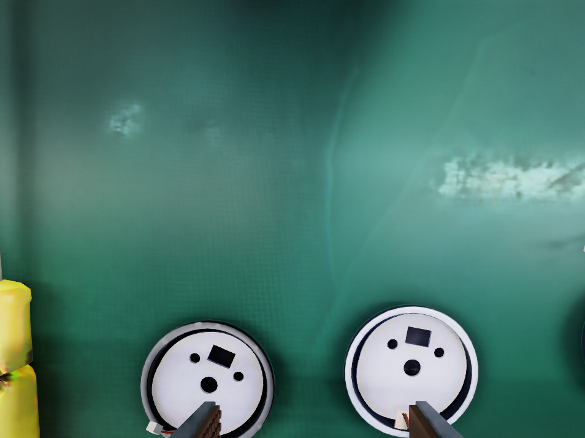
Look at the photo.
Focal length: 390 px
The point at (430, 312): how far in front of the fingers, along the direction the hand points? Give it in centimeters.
2.4
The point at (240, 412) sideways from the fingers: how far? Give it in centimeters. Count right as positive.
-3.8
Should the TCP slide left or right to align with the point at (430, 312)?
right
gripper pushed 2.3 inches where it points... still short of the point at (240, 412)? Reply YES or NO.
NO
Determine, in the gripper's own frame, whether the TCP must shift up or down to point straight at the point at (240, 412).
down
